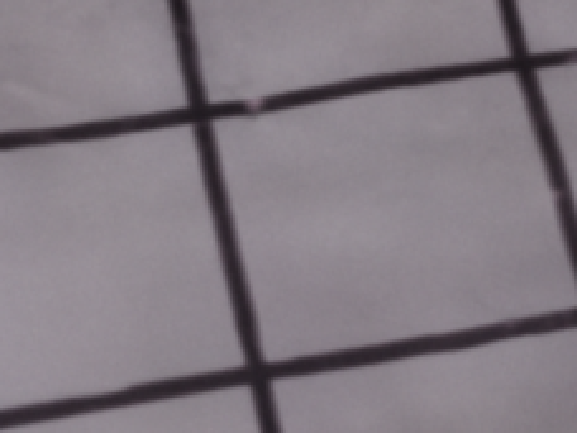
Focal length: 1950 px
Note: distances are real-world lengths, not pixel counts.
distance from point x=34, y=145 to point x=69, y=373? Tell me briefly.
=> About 3.3 centimeters, straight-line.
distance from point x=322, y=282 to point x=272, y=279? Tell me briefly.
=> About 0.7 centimeters, straight-line.
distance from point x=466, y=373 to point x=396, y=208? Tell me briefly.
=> About 2.5 centimeters, straight-line.
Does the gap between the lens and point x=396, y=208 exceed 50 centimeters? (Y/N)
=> N
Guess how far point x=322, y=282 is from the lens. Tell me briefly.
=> About 27.1 centimeters.
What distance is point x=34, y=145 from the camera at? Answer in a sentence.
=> It's roughly 27.2 centimeters from the lens.
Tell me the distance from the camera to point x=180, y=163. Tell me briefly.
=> 27.4 centimeters or so.
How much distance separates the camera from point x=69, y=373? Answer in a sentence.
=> It's about 26.1 centimeters away.
